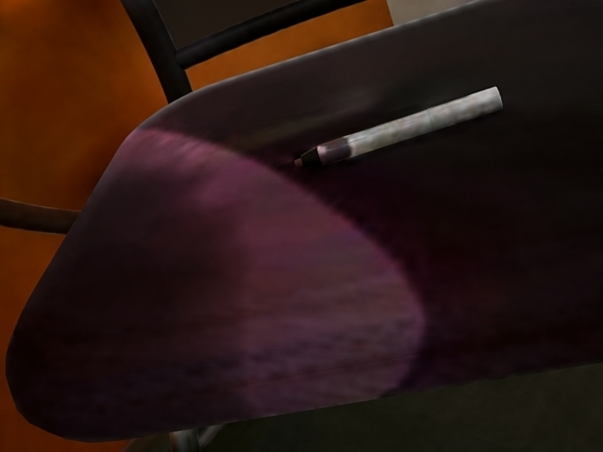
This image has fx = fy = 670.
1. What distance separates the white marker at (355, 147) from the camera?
42.6 centimeters
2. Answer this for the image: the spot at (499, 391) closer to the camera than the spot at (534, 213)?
no
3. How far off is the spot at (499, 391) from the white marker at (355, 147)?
53.9 centimeters
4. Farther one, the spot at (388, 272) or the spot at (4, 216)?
the spot at (4, 216)
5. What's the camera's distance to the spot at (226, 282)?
37.0 centimeters
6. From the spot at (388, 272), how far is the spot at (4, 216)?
33.7 centimeters
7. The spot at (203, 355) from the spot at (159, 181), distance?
20.1 centimeters
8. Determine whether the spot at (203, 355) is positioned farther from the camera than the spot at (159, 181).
no
